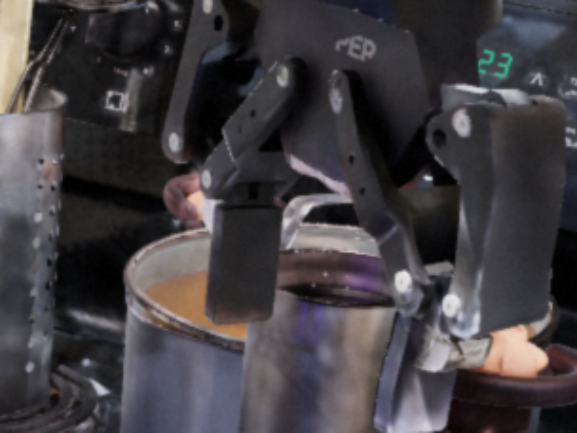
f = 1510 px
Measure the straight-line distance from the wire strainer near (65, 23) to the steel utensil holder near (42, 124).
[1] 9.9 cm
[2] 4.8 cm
[1]
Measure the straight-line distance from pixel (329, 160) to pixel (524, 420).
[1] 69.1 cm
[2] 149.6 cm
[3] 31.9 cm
[3]
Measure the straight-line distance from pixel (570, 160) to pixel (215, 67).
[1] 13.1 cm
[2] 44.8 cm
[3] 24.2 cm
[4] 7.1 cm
[2]
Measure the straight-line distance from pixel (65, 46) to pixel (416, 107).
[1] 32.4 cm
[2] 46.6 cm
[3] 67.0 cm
[3]
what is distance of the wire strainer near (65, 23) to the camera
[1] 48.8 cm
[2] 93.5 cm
[2]
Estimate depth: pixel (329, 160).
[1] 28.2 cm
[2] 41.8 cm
[2]
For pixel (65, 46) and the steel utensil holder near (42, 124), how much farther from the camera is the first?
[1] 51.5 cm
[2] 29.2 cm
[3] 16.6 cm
[3]
